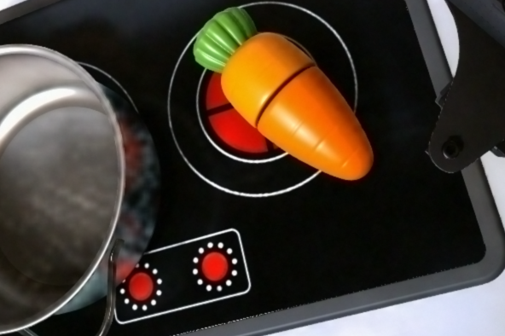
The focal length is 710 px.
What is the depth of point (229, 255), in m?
0.311
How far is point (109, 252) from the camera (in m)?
0.285
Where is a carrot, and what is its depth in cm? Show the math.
Pixel: (337, 132)
Edges: (278, 89), (364, 175)
Size in the image = sqrt((364 - 278)^2 + (175 - 89)^2) = 122 px
Physical size: about 4.9 cm
Distance from the camera = focal length * physical size / size in the image = 710 * 4.9 / 122 = 28.5 cm
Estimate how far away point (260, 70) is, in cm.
28.3
